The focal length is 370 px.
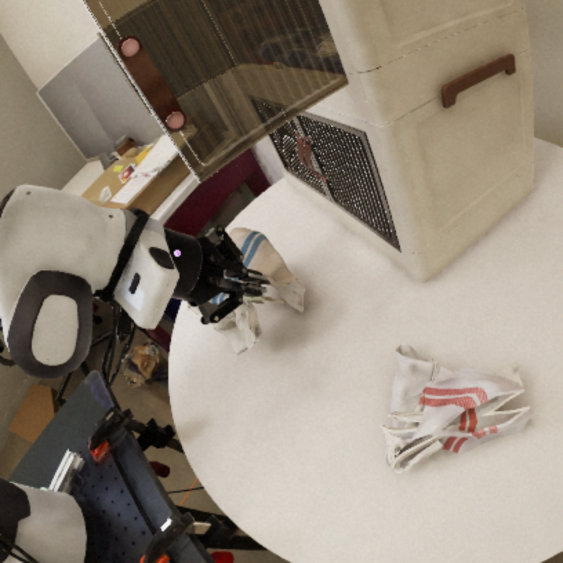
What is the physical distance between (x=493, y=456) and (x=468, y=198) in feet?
1.147

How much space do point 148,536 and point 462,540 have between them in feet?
1.261

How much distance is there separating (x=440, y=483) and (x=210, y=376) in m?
0.395

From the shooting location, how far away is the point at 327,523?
14.95 inches

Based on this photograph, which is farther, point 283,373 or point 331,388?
point 283,373

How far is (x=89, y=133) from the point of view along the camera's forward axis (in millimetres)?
1827

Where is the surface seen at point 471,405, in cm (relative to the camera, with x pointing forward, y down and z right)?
(32.4, 12.4, 18.6)

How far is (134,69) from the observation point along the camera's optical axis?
24.5cm

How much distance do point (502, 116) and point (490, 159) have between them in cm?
6.7

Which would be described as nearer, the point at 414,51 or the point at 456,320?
the point at 414,51

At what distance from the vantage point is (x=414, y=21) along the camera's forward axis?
29.7 cm

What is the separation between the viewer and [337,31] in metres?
0.299

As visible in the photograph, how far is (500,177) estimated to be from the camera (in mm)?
486

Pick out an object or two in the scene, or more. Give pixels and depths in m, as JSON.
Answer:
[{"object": "white storage cabinet", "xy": [432, 71], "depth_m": 0.336}, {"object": "kitchen towel", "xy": [439, 398], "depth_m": 0.360}]

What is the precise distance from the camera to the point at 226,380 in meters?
0.584

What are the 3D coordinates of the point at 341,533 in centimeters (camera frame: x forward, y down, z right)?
(36.5, 29.5, 6.1)

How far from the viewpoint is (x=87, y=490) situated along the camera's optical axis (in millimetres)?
473

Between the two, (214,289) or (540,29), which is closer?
(214,289)
